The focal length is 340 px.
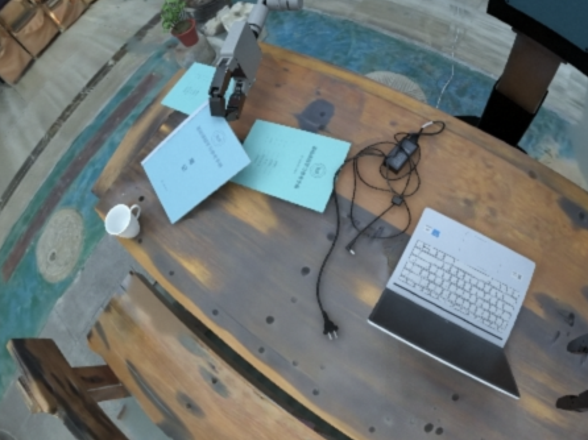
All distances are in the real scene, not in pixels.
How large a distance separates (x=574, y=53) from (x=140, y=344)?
5.057 feet

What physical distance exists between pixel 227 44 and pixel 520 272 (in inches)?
36.01

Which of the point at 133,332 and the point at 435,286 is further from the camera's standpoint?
the point at 133,332

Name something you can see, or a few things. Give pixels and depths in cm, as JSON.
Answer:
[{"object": "bench", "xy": [145, 369], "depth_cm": 107.0}, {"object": "light blue booklet", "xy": [208, 146], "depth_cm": 82.3}, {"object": "small potted plant", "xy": [182, 34], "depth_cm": 172.2}, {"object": "white cup", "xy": [120, 223], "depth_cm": 88.7}, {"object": "potted tree", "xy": [199, 1], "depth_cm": 196.0}, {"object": "light teal booklet", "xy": [299, 162], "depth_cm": 87.6}]

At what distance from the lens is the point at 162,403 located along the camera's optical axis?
3.334 feet

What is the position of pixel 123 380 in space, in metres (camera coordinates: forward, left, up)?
(1.069, 0.636, -0.626)

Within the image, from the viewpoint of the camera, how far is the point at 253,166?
89.9cm

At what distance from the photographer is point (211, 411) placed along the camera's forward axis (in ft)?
3.228

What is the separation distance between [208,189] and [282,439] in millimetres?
807

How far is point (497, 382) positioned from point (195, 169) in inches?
32.57

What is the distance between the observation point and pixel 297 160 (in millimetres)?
880

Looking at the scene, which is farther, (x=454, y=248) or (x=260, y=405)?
(x=260, y=405)

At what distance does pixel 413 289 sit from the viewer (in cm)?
70.9

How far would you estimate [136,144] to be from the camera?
4.720 ft

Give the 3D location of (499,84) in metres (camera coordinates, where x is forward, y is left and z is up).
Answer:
(0.732, -0.556, 0.347)

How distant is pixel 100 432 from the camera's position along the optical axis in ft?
2.510

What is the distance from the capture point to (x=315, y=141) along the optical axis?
88.9cm

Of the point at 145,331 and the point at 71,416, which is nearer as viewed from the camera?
the point at 71,416
